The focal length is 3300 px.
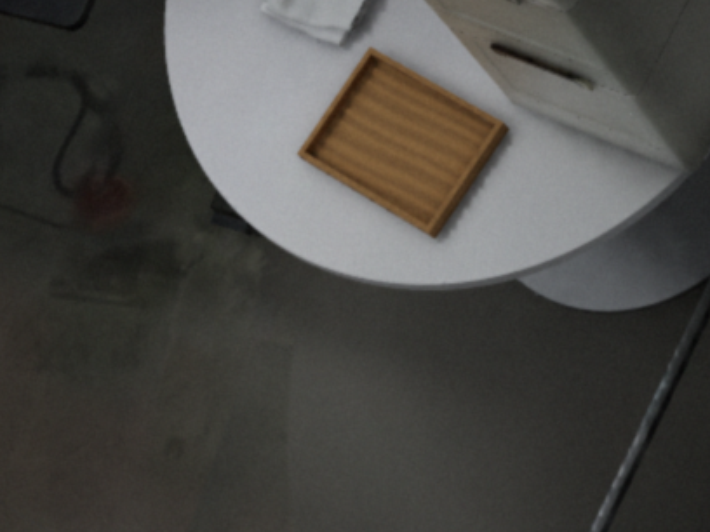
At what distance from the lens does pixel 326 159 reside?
4.54 m

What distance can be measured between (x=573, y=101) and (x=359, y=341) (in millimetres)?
1078

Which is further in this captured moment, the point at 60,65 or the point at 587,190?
the point at 60,65

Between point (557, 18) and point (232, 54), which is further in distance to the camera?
point (232, 54)

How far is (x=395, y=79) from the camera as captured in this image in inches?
178.62

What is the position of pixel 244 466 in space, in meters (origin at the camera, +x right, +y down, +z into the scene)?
(-0.177, 0.321, 5.281)

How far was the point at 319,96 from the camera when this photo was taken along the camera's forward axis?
4.58 metres

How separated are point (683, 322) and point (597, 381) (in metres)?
0.16

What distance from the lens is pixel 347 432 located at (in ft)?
17.17

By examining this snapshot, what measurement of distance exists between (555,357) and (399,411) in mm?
267

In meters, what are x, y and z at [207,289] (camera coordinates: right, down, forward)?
(-0.241, 0.038, 5.413)

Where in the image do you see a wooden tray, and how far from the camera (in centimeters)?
(460,183), 442.6 centimeters

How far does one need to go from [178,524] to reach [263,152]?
92.1 cm

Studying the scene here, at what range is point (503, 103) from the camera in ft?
14.67

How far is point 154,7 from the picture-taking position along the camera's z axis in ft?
18.49

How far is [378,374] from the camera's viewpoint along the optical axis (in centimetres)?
524.6

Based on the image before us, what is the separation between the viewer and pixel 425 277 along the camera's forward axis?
4.43 meters

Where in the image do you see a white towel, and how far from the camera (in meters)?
(341, 39), 4.576 meters

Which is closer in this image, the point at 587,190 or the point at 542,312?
the point at 587,190
